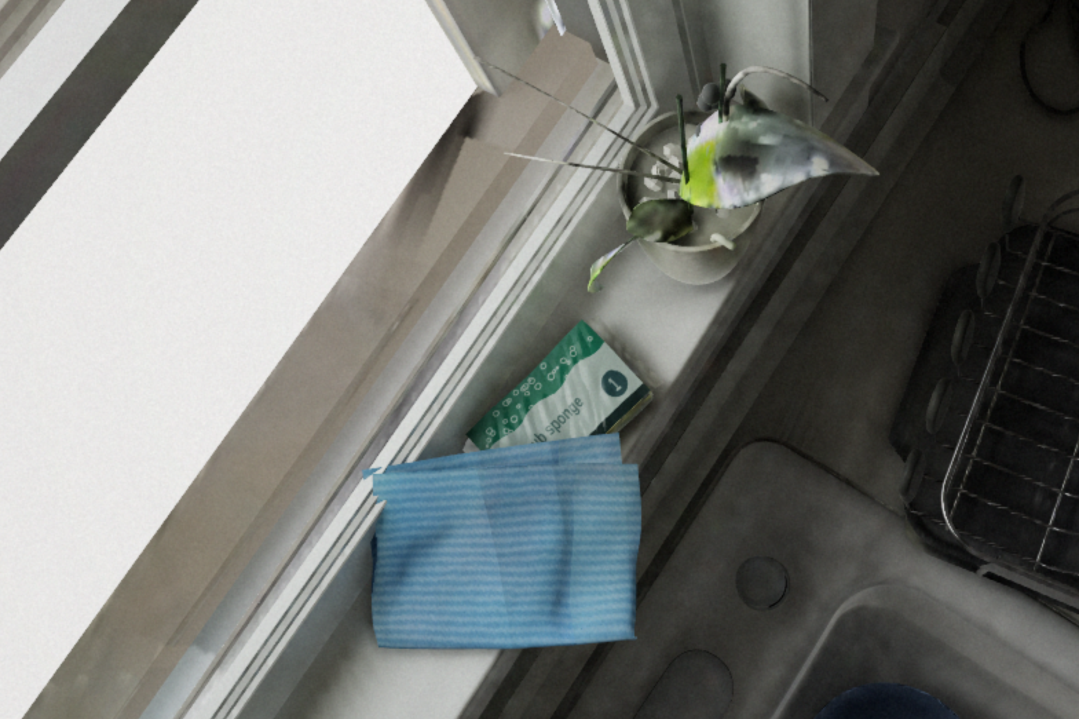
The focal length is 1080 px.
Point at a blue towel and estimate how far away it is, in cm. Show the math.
Pixel: (498, 559)
Edge pixels: (371, 554), (639, 536)
Apparent span = √((639 − 371)² + (554 − 536)²) = 269 px
Physical span ≈ 17.4 cm
Distance from the camera = focal length × physical span ÷ apparent span = 1080 × 17.4 ÷ 269 = 69.9 cm
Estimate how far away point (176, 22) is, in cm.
34.9
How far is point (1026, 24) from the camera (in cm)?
105.4
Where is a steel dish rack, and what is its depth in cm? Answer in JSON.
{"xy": [1056, 364], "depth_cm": 92.6}
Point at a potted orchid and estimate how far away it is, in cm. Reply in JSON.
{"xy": [705, 229], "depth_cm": 66.4}
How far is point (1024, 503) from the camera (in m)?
0.896
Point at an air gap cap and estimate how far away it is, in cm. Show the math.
Pixel: (752, 580)
Edge pixels: (743, 603), (781, 564)
Apparent span = √((781 − 743)² + (603 − 564)²) = 54 px
Physical span ≈ 4.4 cm
Distance from the camera = focal length × physical span ÷ apparent span = 1080 × 4.4 ÷ 54 = 88.0 cm
